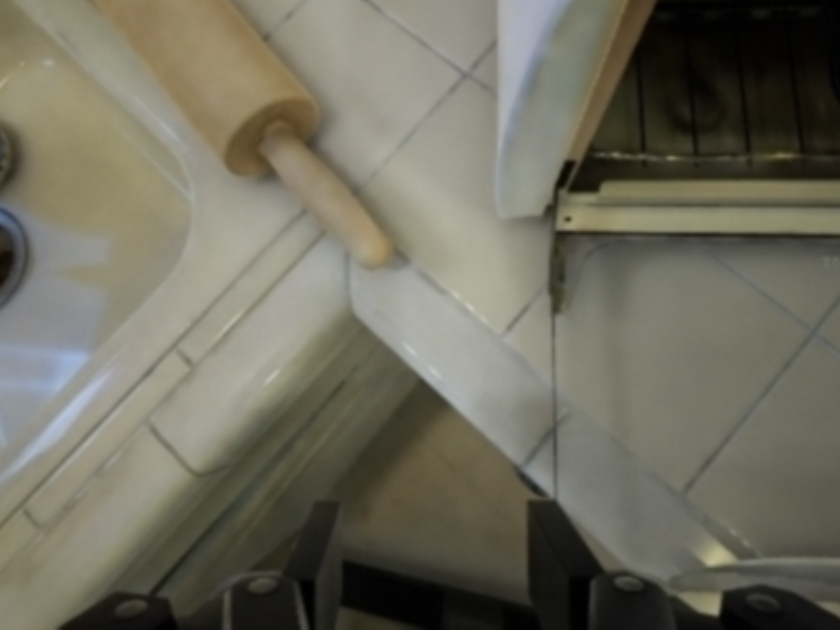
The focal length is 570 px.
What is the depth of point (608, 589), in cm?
9.1
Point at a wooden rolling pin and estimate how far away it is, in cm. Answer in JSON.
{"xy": [262, 139], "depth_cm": 29.7}
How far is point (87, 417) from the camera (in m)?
0.311
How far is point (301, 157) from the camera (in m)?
0.291
